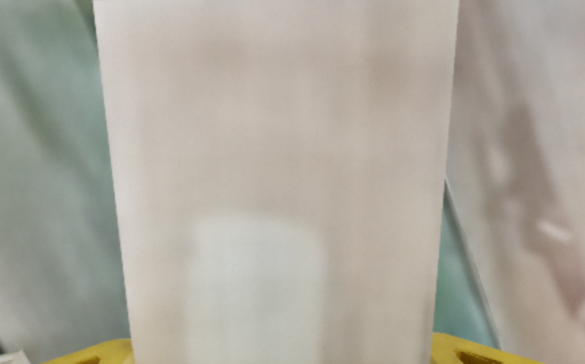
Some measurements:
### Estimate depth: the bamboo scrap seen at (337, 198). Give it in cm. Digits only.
7.3

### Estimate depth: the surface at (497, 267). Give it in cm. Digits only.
12.2

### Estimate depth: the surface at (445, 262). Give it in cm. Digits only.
12.2

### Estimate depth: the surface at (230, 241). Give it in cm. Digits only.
7.8

